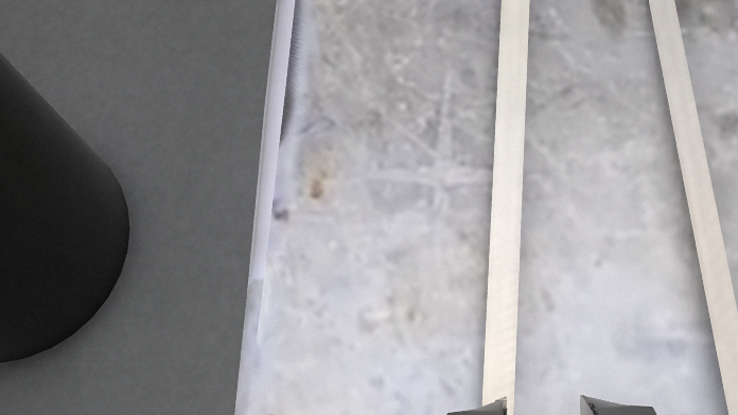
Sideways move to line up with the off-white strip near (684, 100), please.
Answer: 40 mm to the right.
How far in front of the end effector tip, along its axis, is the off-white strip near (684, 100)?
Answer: Around 60 mm.
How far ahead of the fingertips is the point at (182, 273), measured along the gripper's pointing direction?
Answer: Around 288 mm.
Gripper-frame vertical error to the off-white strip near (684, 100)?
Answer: 68 mm up.
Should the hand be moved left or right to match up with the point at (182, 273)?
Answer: Left.
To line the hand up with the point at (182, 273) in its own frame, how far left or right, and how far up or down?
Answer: 173 mm to the left and 19 mm down.
